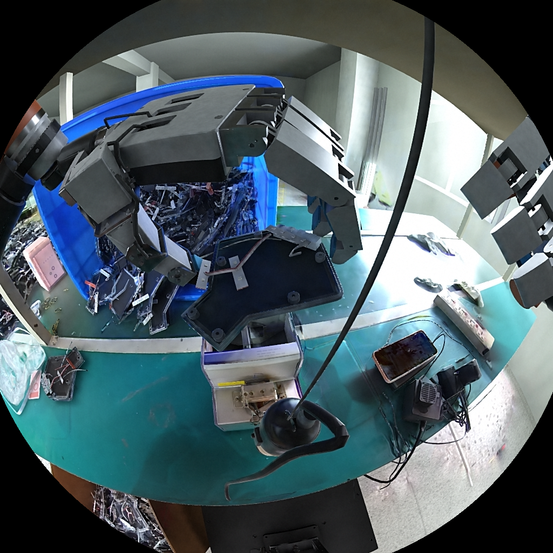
foreground pick, the beige power strip at (464, 324) vs the phone at (394, 361): The phone.
sensor-to-spot at pixel (213, 329) distance: 0.16 metres.
distance camera to the spot at pixel (130, 153): 0.09 metres.
